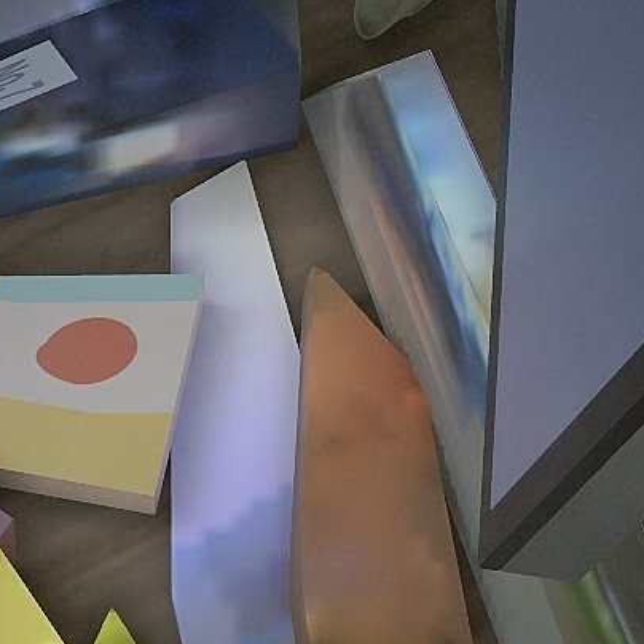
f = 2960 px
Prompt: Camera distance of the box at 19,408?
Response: Around 804 mm.

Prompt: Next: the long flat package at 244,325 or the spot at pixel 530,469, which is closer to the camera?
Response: The spot at pixel 530,469.

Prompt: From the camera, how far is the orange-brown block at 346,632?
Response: Around 786 mm.

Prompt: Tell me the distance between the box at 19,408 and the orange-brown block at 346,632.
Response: Around 108 mm.

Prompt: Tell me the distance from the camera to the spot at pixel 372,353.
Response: Around 815 mm.

